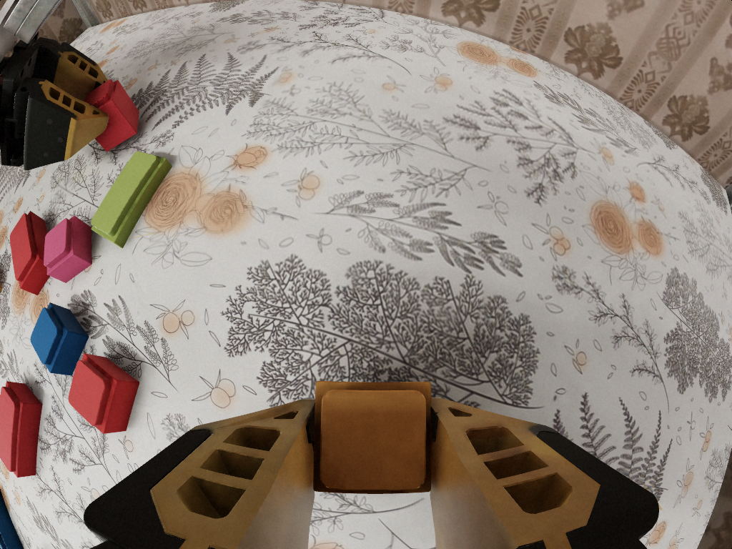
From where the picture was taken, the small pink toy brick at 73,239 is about 13.9 centimeters away.
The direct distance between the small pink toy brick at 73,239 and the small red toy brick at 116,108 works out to 9.7 centimeters.
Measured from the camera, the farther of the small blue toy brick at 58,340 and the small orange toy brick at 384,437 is the small blue toy brick.
